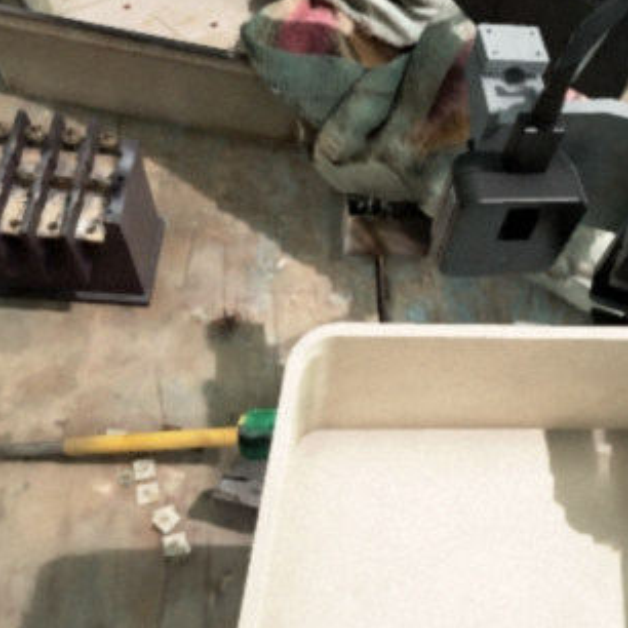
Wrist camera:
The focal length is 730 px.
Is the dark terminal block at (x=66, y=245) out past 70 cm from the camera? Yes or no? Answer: no
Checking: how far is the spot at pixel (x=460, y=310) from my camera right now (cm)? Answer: 41.3
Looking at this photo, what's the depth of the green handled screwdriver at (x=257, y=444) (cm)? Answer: 33.0
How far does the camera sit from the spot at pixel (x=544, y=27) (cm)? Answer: 26.6
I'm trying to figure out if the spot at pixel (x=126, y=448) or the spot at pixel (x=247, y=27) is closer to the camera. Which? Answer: spot at pixel (x=126, y=448)
